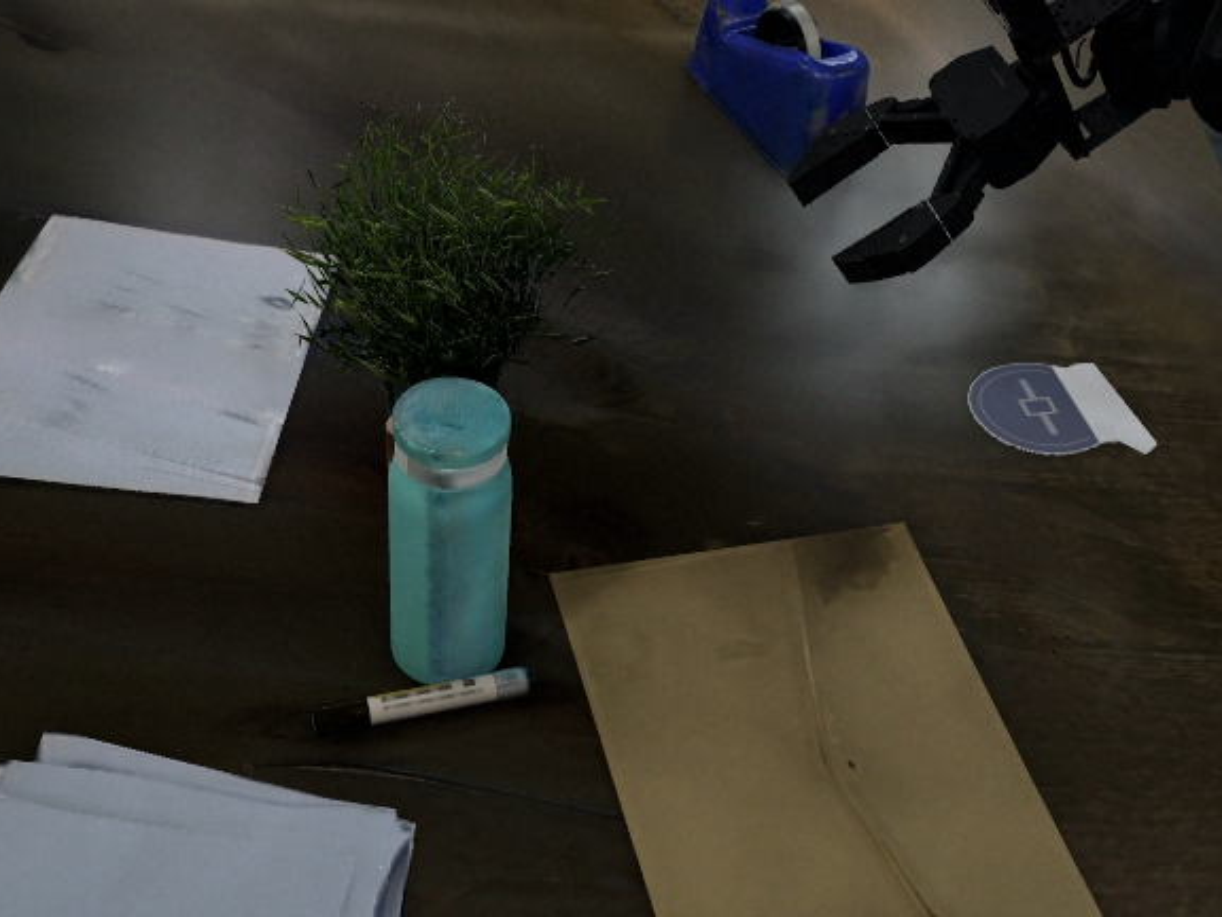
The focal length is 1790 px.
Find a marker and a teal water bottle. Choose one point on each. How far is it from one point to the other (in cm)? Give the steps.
Marker: pixel (450, 690), depth ≈ 107.1 cm
Teal water bottle: pixel (457, 618), depth ≈ 104.9 cm
Difference in the image plane ≈ 4.6 cm
Depth difference = 107.1 - 104.9 = 2.2 cm
Straight-line distance = √(difference in the image plane² + depth difference²) = √(4.6² + 2.2²) = 5.1 cm
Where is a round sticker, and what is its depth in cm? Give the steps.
Location: (1027, 410)
Opposite edges: (970, 408), (1128, 408)
Span in pixels = 1128 - 970 = 158 px
True span ≈ 12.7 cm
Distance from the camera = focal length · true span / span in pixels = 1790 · 12.7 / 158 = 143.9 cm
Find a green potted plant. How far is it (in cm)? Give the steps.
Location: (467, 347)
Opposite edges: (331, 186), (536, 337)
Span in pixels = √((536 - 331)² + (337 - 186)²) = 255 px
True span ≈ 16.1 cm
Distance from the camera = focal length · true span / span in pixels = 1790 · 16.1 / 255 = 113.0 cm
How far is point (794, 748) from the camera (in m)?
1.09
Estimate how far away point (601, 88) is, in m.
1.62
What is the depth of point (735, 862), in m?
1.02
